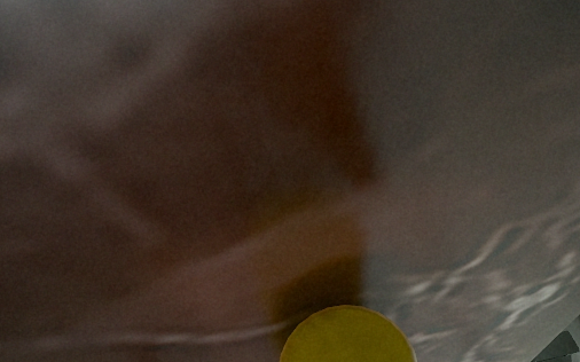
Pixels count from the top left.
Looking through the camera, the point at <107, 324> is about 89 millimeters away.
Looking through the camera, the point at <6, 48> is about 50 millimeters away.
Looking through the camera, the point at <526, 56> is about 66 millimeters away.
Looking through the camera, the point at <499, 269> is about 110 millimeters away.
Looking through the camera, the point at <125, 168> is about 65 millimeters away.
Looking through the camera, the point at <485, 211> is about 92 millimeters away.
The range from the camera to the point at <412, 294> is 109 millimeters.
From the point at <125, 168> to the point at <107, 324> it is 36 millimeters.
